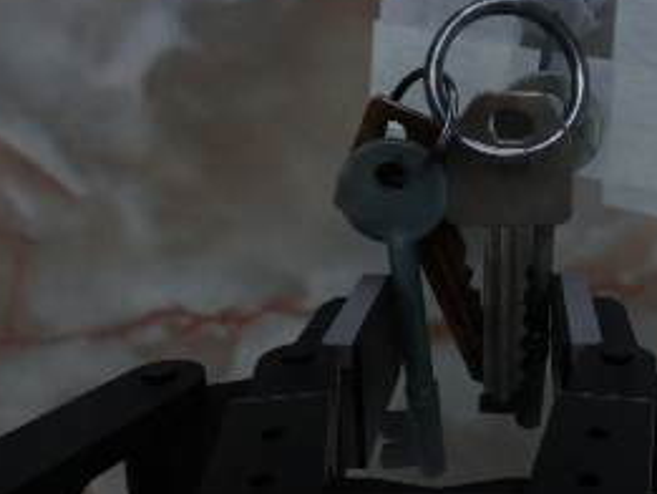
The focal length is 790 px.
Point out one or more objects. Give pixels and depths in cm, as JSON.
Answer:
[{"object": "keys", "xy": [436, 187], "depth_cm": 14.7}]

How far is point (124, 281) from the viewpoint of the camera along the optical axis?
10.67 inches

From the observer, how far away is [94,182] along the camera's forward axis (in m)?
0.25

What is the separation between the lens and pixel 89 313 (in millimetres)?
282

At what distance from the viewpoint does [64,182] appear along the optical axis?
25.6 centimetres

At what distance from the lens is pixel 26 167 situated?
10.10 inches

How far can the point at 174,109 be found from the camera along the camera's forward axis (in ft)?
0.76

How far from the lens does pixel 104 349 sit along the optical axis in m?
0.29

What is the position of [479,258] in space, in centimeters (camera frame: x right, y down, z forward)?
(4.6, 0.3, 23.3)

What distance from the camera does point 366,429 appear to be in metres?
0.14
